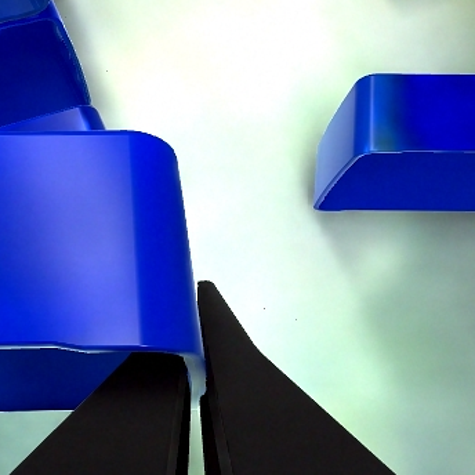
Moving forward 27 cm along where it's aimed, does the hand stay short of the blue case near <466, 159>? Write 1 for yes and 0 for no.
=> 0
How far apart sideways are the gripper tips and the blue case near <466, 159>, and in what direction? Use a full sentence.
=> The left/right displacement of the blue case near <466, 159> relative to the tool tip is 13.5 cm to the right.
